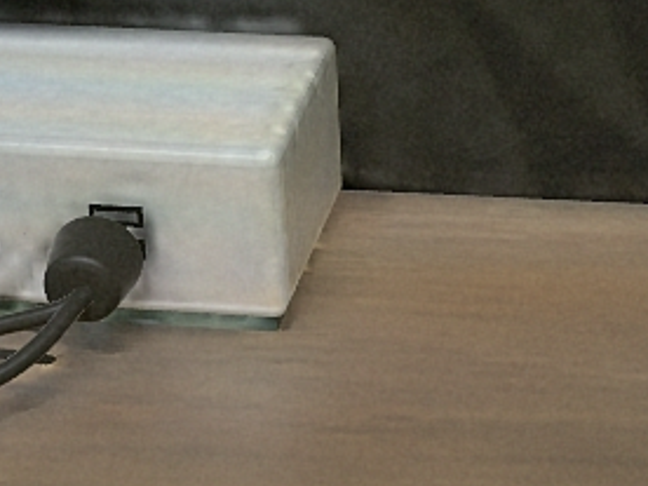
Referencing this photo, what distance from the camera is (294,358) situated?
0.760 m

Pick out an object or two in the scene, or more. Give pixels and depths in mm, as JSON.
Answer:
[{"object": "white power outlet box", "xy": [214, 198], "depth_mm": 756}]

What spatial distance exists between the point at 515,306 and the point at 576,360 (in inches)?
1.15

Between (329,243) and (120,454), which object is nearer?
(120,454)

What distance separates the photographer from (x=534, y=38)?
80.4cm

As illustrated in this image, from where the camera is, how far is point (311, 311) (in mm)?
779

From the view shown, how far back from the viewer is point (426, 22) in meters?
0.806

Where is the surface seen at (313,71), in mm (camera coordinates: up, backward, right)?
(42, -790, -3)

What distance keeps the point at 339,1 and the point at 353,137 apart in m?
0.038

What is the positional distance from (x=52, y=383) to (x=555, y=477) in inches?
4.88

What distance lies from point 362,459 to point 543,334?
6.7 centimetres

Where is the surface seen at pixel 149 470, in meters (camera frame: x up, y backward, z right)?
(-0.051, -0.721, -0.039)

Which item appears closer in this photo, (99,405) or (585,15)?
(99,405)

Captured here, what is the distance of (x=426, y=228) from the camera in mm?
813

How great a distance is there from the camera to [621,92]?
80.8cm

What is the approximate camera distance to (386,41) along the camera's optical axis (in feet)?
2.671

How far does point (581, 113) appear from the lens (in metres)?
0.813

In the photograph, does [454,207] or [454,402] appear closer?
[454,402]
